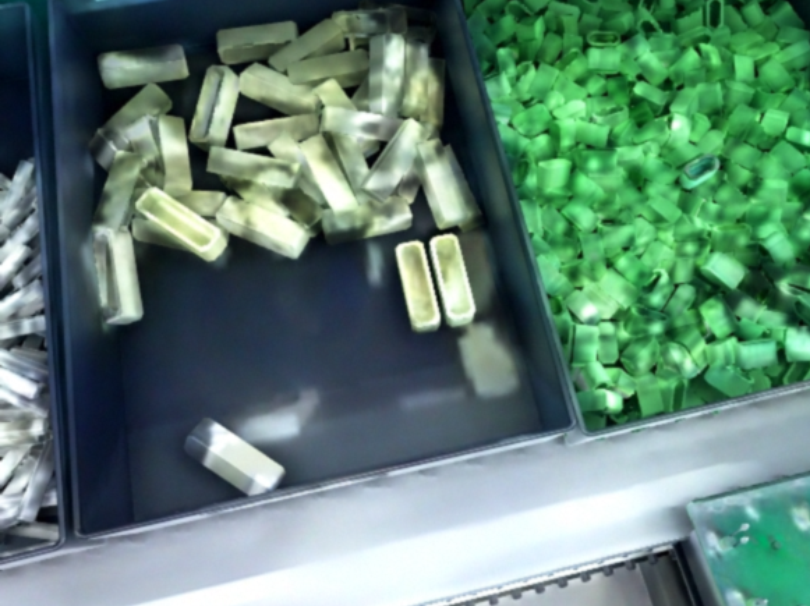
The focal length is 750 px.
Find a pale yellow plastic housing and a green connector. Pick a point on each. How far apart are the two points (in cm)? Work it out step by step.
Pale yellow plastic housing: at (449, 251), depth ≈ 30.7 cm
Green connector: at (791, 137), depth ≈ 31.2 cm
Gap in the image plane ≈ 15.0 cm
Depth gap = 31.2 - 30.7 = 0.5 cm
Total distance = √(gap in the image plane² + depth gap²) = √(15.0² + 0.5²) = 15.0 cm
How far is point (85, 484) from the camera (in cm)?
24.2
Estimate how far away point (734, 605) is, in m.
0.240
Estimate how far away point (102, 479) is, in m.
0.254
